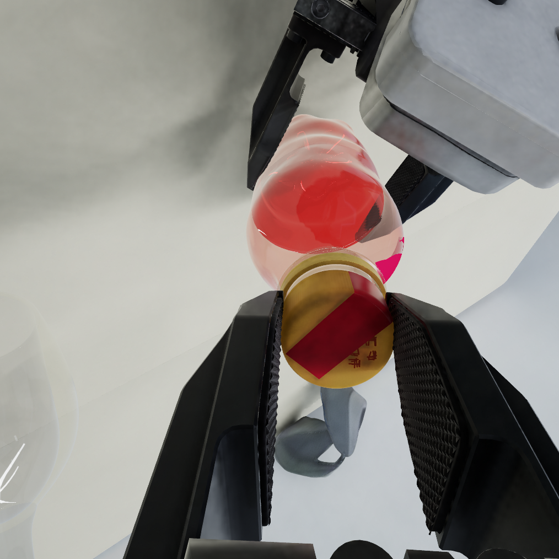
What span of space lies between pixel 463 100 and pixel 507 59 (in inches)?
0.45

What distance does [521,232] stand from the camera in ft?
2.208

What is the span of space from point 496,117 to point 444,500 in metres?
0.066

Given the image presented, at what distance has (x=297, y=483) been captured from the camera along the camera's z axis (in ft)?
2.175

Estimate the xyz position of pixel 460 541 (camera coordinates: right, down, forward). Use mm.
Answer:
(30, 43, 68)

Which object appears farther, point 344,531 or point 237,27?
point 344,531

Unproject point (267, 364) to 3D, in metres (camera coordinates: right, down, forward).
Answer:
(-0.002, 0.014, 0.069)

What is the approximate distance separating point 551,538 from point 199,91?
0.190 m

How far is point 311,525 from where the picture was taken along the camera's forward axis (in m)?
0.629

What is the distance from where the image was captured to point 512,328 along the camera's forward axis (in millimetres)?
842

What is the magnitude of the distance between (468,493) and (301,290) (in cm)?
5.5

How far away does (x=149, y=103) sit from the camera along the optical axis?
17.2 cm

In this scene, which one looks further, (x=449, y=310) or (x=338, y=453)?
(x=449, y=310)

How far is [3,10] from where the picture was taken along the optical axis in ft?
0.408

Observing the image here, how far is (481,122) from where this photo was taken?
0.072 metres

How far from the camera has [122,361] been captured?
0.297 meters

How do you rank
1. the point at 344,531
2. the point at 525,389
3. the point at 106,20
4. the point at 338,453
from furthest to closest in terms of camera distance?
the point at 525,389 → the point at 338,453 → the point at 344,531 → the point at 106,20
